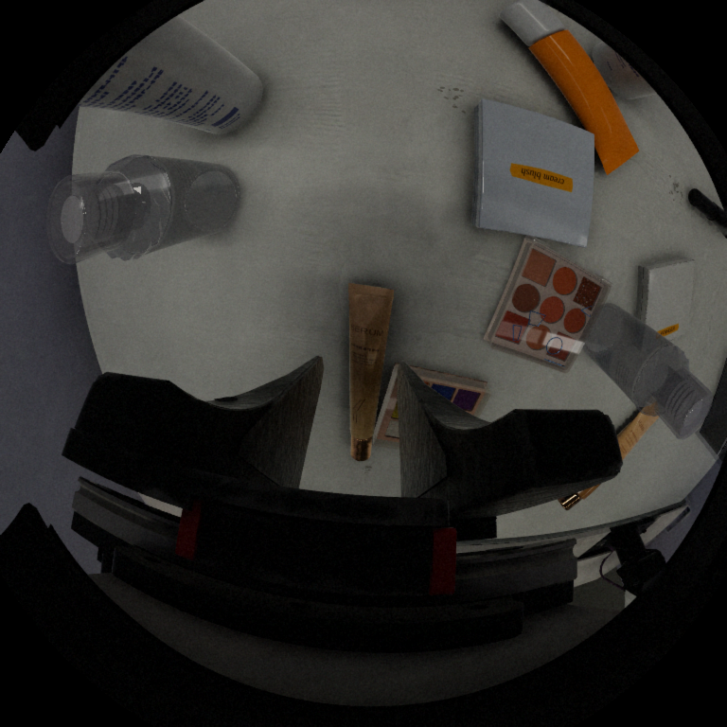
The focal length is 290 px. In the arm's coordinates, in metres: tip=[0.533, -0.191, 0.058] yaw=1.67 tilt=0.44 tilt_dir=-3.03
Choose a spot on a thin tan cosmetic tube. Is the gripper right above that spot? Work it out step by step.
Thin tan cosmetic tube: pixel (366, 373)
Where the gripper would land: (363, 331)
Gap right in the picture ≈ 0.003 m
Gap up in the picture ≈ -0.026 m
Picture right, in the arm's axes = (cos(yaw), sin(yaw)) = (cos(1.67), sin(1.67)) = (-0.099, 0.995)
Picture up, in the arm's axes = (-sin(yaw), cos(yaw)) = (-0.995, -0.099)
Move = gap right × picture right + gap up × picture up = 0.003 × (-0.099, 0.995) + (-0.026) × (-0.995, -0.099) = (0.026, 0.006) m
Goal = tip + move = (0.533, -0.191) + (0.026, 0.006) = (0.559, -0.185) m
Length of the move = √(0.026² + 0.006²) = 0.027 m
Lined up (within 0.02 m)? 0.027 ≥ 0.02, so no
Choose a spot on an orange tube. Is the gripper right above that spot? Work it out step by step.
Orange tube: pixel (607, 151)
Where the gripper would land: (363, 331)
Gap right in the picture ≈ 0.140 m
Gap up in the picture ≈ 0.135 m
Picture right, in the arm's axes = (cos(yaw), sin(yaw)) = (cos(1.67), sin(1.67)) = (-0.099, 0.995)
Picture up, in the arm's axes = (-sin(yaw), cos(yaw)) = (-0.995, -0.099)
Move = gap right × picture right + gap up × picture up = 0.140 × (-0.099, 0.995) + 0.135 × (-0.995, -0.099) = (-0.148, 0.126) m
Goal = tip + move = (0.533, -0.191) + (-0.148, 0.126) = (0.385, -0.065) m
Length of the move = √((-0.148)² + 0.126²) = 0.194 m
Lined up (within 0.02 m)? 0.194 ≥ 0.02, so no
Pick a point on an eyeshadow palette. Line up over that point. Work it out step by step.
Eyeshadow palette: pixel (552, 286)
Where the gripper would land: (363, 331)
Gap right in the picture ≈ 0.110 m
Gap up in the picture ≈ 0.041 m
Picture right, in the arm's axes = (cos(yaw), sin(yaw)) = (cos(1.67), sin(1.67)) = (-0.099, 0.995)
Picture up, in the arm's axes = (-sin(yaw), cos(yaw)) = (-0.995, -0.099)
Move = gap right × picture right + gap up × picture up = 0.110 × (-0.099, 0.995) + 0.041 × (-0.995, -0.099) = (-0.052, 0.105) m
Goal = tip + move = (0.533, -0.191) + (-0.052, 0.105) = (0.481, -0.086) m
Length of the move = √((-0.052)² + 0.105²) = 0.117 m
Lined up already (within 0.02 m)? 0.117 ≥ 0.02, so no
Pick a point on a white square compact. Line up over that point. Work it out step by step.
White square compact: pixel (546, 189)
Where the gripper would land: (363, 331)
Gap right in the picture ≈ 0.093 m
Gap up in the picture ≈ 0.094 m
Picture right, in the arm's axes = (cos(yaw), sin(yaw)) = (cos(1.67), sin(1.67)) = (-0.099, 0.995)
Picture up, in the arm's axes = (-sin(yaw), cos(yaw)) = (-0.995, -0.099)
Move = gap right × picture right + gap up × picture up = 0.093 × (-0.099, 0.995) + 0.094 × (-0.995, -0.099) = (-0.103, 0.083) m
Goal = tip + move = (0.533, -0.191) + (-0.103, 0.083) = (0.430, -0.108) m
Length of the move = √((-0.103)² + 0.083²) = 0.132 m
Lined up already (within 0.02 m)? 0.132 ≥ 0.02, so no
